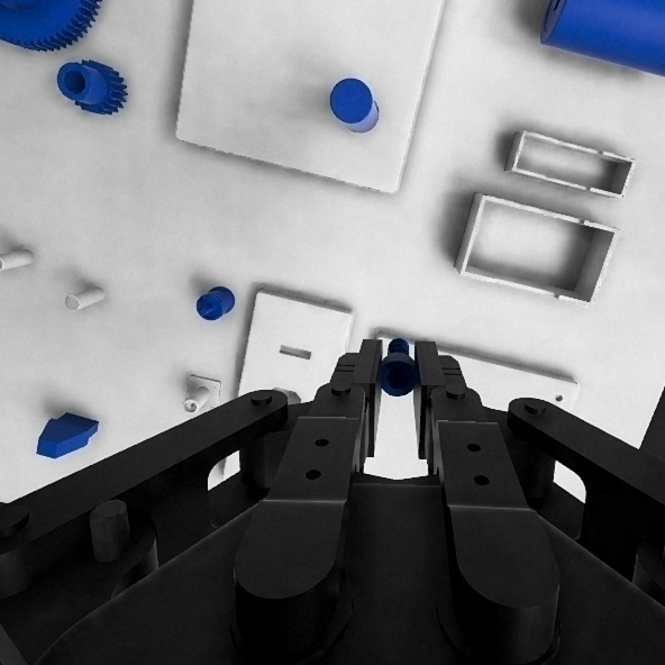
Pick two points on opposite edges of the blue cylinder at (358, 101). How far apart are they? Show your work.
Physical size ≈ 1.5 cm
Opposite edges: (340, 120), (369, 91)
Size in pixels = √((369 - 340)² + (120 - 91)²) = 41 px
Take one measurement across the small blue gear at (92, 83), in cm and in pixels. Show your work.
Physical size ≈ 2.3 cm
Opposite edges: (84, 109), (100, 63)
Size in pixels = √((100 - 84)² + (109 - 63)²) = 49 px
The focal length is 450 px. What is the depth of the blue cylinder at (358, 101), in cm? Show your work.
Depth = focal length · physical size / size in pixels = 450 · 1.5 / 41 = 16.5 cm
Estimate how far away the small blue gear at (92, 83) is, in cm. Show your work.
Depth = focal length · physical size / size in pixels = 450 · 2.3 / 49 = 21.1 cm
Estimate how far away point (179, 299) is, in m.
0.237
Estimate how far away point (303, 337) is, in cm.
23.2
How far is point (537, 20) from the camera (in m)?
0.206
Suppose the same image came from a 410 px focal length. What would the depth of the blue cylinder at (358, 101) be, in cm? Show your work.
Depth = focal length · physical size / size in pixels = 410 · 1.5 / 41 = 15.0 cm
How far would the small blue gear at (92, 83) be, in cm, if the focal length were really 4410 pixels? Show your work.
Depth = focal length · physical size / size in pixels = 4410 · 2.3 / 49 = 207.0 cm
